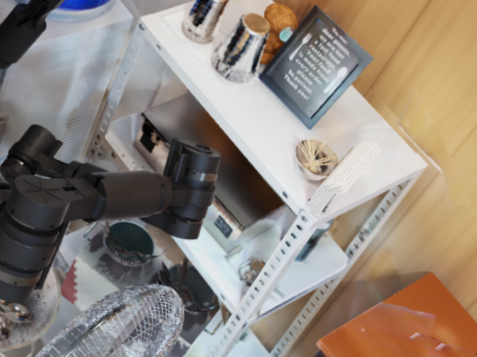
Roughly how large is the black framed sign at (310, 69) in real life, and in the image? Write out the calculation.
Real size ≈ 17.2 cm
Endpoints: (281, 102), (345, 31)
Apparent size = √((345 − 281)² + (102 − 31)²) = 96 px
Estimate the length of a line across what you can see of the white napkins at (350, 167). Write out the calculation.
Real size ≈ 15.9 cm
Endpoints: (312, 211), (373, 142)
Apparent size = √((373 − 312)² + (211 − 142)²) = 92 px
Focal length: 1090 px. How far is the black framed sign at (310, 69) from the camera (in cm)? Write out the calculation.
Depth = focal length × real size ÷ apparent size = 1090 × 17.2 ÷ 96 = 195.3 cm
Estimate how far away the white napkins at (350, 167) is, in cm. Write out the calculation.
Depth = focal length × real size ÷ apparent size = 1090 × 15.9 ÷ 92 = 188.4 cm
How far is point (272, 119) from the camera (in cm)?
193.4
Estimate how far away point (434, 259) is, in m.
2.051
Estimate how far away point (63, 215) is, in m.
1.540
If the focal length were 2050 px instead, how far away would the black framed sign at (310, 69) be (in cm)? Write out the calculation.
Depth = focal length × real size ÷ apparent size = 2050 × 17.2 ÷ 96 = 367.3 cm
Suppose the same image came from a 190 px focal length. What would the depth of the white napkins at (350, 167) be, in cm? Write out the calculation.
Depth = focal length × real size ÷ apparent size = 190 × 15.9 ÷ 92 = 32.8 cm
